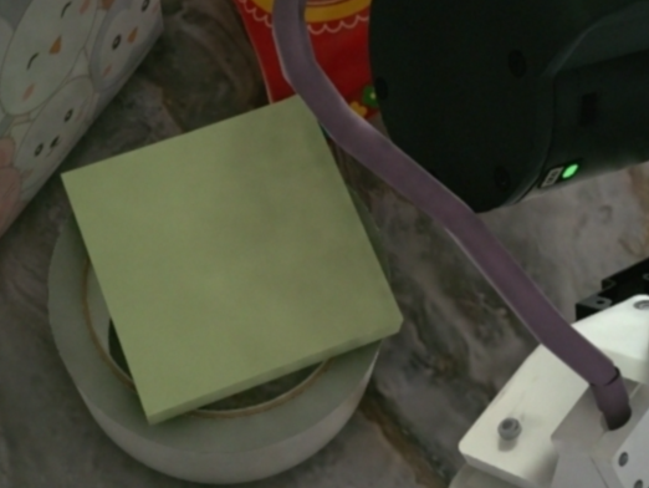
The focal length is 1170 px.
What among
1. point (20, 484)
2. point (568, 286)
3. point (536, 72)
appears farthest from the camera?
point (568, 286)

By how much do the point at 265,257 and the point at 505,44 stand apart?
0.13 meters

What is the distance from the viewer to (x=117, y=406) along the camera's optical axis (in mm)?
325

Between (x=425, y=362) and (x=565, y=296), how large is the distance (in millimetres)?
54

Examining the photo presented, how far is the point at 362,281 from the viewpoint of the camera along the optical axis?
33.0 cm

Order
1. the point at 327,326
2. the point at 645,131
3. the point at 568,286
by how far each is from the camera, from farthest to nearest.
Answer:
the point at 568,286 → the point at 327,326 → the point at 645,131

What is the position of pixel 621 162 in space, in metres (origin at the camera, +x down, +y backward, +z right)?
(-0.017, -0.238, 0.061)

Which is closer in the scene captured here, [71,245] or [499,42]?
[499,42]

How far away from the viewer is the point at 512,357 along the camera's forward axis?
38.6 cm

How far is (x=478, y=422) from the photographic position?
282 mm

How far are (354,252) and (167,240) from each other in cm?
5.3

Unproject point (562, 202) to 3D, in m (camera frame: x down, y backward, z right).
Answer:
(-0.015, -0.409, 0.083)

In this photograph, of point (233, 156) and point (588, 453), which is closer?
point (588, 453)

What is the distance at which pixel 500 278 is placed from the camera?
21.6 centimetres

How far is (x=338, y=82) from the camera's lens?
1.193 feet

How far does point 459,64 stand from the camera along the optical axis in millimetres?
228

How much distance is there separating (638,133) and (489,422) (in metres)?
0.09

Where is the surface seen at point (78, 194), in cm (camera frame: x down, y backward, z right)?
(-1.4, -33.6, -7.0)

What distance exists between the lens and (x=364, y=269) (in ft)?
1.09

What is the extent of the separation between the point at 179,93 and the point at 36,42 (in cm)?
8.6

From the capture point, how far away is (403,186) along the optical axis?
0.705 ft

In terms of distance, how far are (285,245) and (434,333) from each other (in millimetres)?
79

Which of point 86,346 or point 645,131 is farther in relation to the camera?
point 86,346
